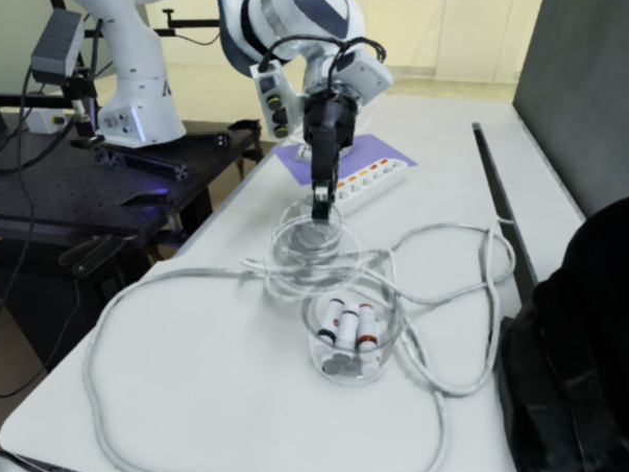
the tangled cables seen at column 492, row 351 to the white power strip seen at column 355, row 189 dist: 449 mm
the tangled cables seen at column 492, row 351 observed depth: 478 mm
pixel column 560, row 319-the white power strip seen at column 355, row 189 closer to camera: pixel column 560, row 319
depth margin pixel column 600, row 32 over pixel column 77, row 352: 330 mm
